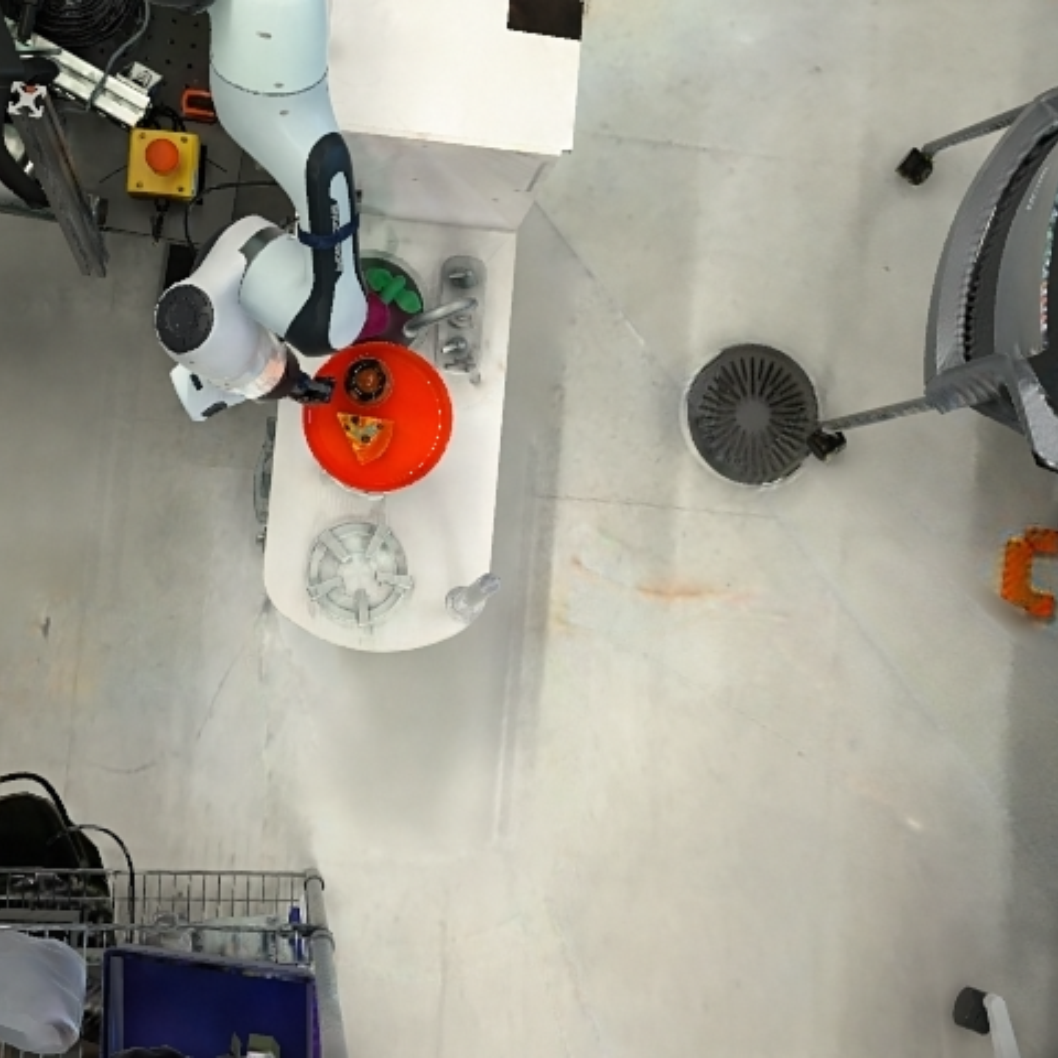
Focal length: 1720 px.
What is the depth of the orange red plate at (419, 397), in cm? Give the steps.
Actual size ≈ 18.3 cm
Edges: (302, 416), (453, 416)
Size in pixels = 453 - 302 = 151 px
Distance from the camera = focal length · actual size / size in pixels = 1720 · 18.3 / 151 = 208.5 cm
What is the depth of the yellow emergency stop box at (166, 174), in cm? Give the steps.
Actual size ≈ 9.1 cm
Edges: (163, 211), (170, 132)
Size in pixels = √((170 - 163)² + (211 - 132)²) = 79 px
Distance from the camera = focal length · actual size / size in pixels = 1720 · 9.1 / 79 = 198.1 cm
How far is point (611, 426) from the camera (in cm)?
280.4
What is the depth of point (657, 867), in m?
2.766
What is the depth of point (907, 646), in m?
2.847
